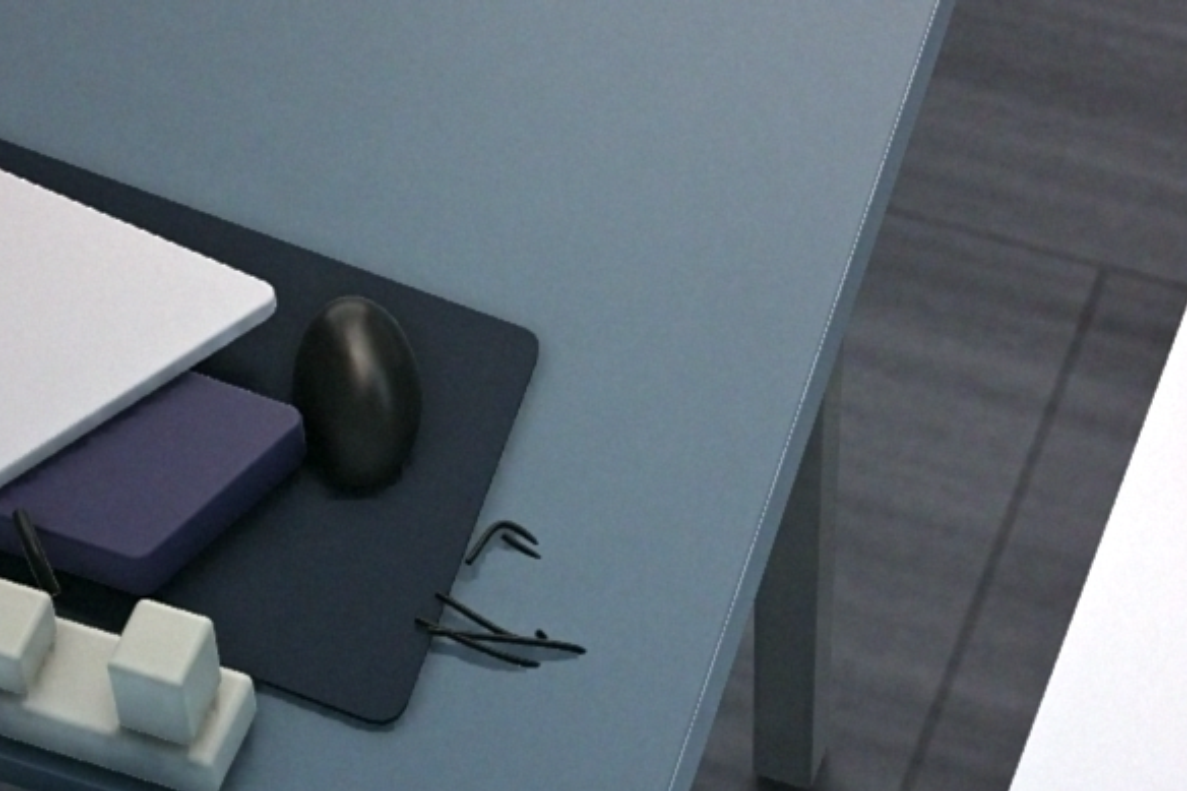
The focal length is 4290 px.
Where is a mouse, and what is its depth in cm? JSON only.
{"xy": [362, 411], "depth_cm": 199.0}
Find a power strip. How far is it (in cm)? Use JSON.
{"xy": [102, 712], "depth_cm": 190.8}
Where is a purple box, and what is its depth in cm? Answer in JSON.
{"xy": [177, 460], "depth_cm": 197.8}
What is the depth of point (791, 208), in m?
2.084
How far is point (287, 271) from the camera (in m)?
2.075
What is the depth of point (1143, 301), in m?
2.949
